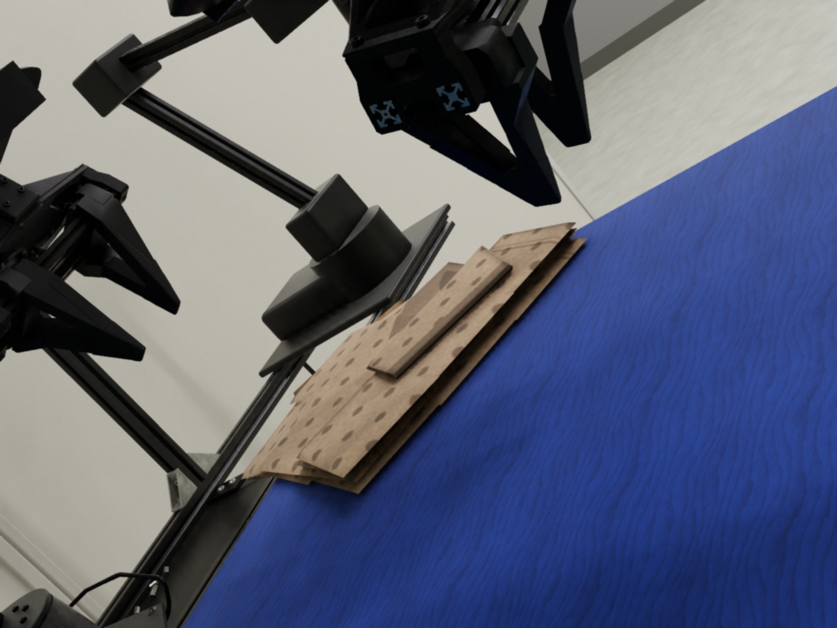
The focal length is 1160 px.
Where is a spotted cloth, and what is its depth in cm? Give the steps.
Position in the image: (327, 446)
Edges: (291, 480), (522, 230)
Span in pixels = √((522 − 291)² + (480 − 230)²) = 340 px
True span ≈ 21.6 cm
Depth = focal length × true span ÷ span in pixels = 1160 × 21.6 ÷ 340 = 73.7 cm
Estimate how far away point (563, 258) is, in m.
0.697
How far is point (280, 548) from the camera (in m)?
0.655
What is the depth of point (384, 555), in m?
0.554
